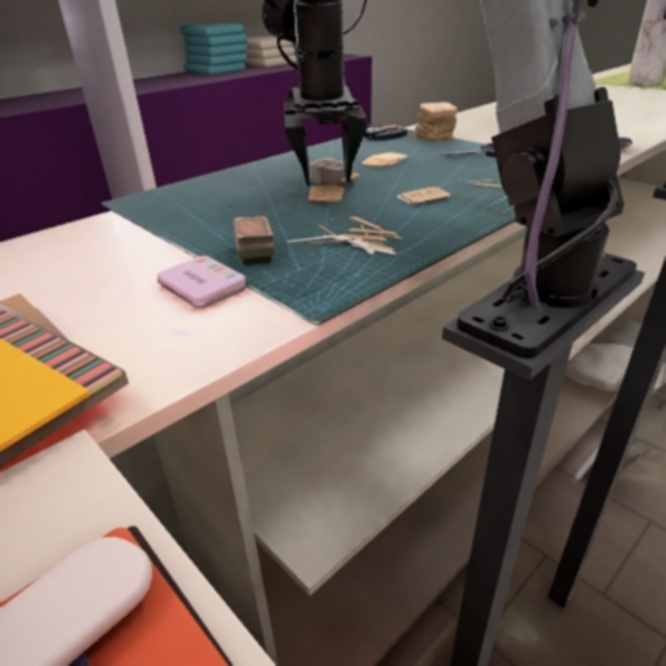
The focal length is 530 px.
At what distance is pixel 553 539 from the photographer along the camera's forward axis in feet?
4.746

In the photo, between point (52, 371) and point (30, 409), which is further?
point (52, 371)

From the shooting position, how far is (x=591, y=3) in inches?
32.66

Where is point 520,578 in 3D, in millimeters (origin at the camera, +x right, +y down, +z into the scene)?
(482, 629, 1356)

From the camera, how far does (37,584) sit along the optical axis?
225 mm

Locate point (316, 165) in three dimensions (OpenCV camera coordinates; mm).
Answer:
(-24, -242, 764)

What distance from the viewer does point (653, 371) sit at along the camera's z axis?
0.881 metres

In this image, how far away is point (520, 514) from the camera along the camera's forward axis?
2.003ft

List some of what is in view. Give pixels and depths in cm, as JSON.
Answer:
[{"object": "lilac box", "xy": [202, 272], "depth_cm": 52.5}, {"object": "rectangular block", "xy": [249, 242], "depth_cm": 53.8}]

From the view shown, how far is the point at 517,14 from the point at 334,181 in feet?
1.285

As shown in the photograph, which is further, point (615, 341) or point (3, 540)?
point (615, 341)

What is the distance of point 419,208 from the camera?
0.679 meters

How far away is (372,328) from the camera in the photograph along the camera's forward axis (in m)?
1.184

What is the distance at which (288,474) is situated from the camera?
0.841 meters

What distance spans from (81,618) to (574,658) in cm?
132.8

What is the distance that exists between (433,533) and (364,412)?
43.1 centimetres

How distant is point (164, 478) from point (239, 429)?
161mm

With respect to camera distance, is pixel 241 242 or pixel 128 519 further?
pixel 241 242
